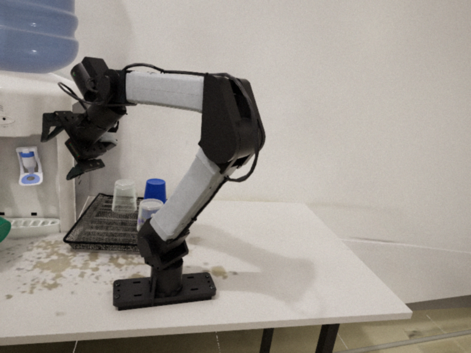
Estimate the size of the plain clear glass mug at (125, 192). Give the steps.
True span: about 10.5 cm
Opposite edges: (123, 214), (127, 179)
Span in the image = sqrt((127 - 123)^2 + (214 - 179)^2) = 35 px
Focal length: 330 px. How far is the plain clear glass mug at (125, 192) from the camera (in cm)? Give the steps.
Distance from the camera = focal length * true span / span in the image = 330 * 10.5 / 35 = 99.0 cm
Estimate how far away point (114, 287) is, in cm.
64.2
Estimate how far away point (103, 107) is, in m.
0.622
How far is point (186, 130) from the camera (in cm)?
109.5
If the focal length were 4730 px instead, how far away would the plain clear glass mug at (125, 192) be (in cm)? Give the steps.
Distance from the camera = focal length * true span / span in the image = 4730 * 10.5 / 35 = 1419.0 cm
